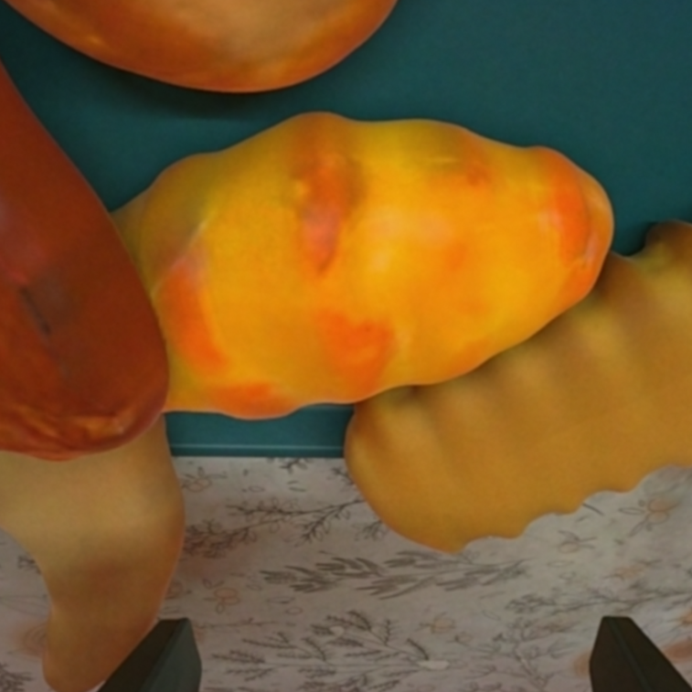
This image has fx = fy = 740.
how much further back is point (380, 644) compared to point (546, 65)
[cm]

18.7 cm

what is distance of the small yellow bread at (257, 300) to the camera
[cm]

14.1 cm

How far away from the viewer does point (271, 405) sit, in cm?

16.1 cm

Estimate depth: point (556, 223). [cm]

14.3 cm

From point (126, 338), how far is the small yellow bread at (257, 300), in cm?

2.5 cm

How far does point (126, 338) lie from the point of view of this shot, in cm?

13.3 cm

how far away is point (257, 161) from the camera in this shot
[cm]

14.0 cm

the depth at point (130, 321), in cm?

13.4 cm

